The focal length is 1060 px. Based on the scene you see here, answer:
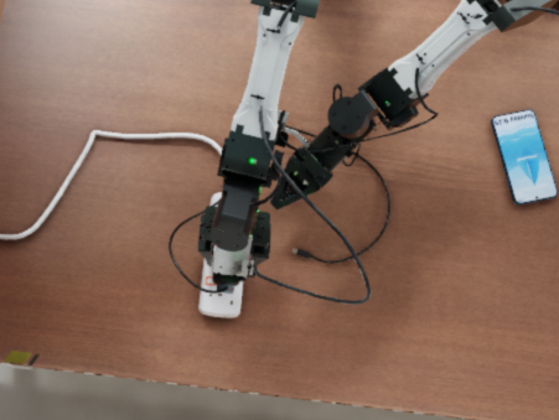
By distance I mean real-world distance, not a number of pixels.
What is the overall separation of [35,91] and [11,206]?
206 mm

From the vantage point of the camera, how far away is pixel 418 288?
1770mm

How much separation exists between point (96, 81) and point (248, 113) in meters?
0.44

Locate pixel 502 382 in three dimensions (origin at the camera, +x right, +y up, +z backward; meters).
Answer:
(0.358, -0.277, -1.745)

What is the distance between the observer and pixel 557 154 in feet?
6.03

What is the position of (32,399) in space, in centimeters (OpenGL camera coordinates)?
(-56.6, -43.6, -241.3)

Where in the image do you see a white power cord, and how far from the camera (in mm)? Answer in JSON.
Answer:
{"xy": [123, 135], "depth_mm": 1783}

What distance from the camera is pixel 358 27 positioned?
1867 mm

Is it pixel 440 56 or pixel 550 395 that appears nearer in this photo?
pixel 440 56

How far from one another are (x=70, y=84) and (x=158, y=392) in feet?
2.95

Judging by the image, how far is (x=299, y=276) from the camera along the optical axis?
176.0 cm

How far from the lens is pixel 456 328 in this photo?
5.771 feet

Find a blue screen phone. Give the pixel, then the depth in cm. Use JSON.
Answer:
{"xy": [523, 138], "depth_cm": 183.1}

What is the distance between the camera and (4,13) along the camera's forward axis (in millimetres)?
1828

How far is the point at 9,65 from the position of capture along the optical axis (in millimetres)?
1807

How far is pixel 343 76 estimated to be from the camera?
1.84 metres

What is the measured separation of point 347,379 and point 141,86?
60.4cm

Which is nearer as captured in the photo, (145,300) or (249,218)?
(249,218)

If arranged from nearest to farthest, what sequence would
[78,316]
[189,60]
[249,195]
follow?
[249,195] < [78,316] < [189,60]
